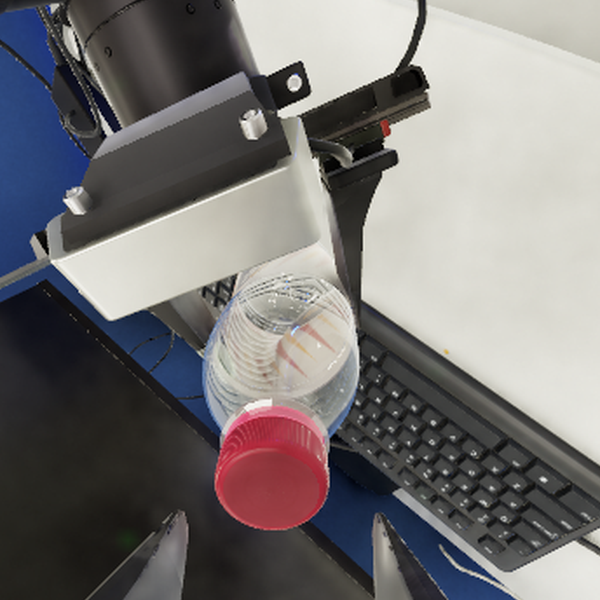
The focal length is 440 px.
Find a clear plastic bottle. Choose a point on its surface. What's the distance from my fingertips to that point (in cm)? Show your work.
Where the fingertips would meet: at (275, 531), depth ≈ 10.5 cm
Clear plastic bottle: at (252, 354), depth ≈ 14.3 cm
Ahead = object depth − fingertip depth = 14.3 − 10.5 = 3.8 cm
Right of the fingertips ≈ -0.8 cm
Down from the fingertips ≈ -4.3 cm
Straight-line distance = √(ahead² + right² + down²) = √(3.8² + (-0.8)² + (-4.3)²) = 5.8 cm
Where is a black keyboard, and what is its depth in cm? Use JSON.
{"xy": [470, 477], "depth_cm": 36.6}
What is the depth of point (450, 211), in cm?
27.4
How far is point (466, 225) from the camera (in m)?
0.272
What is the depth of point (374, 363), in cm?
37.4
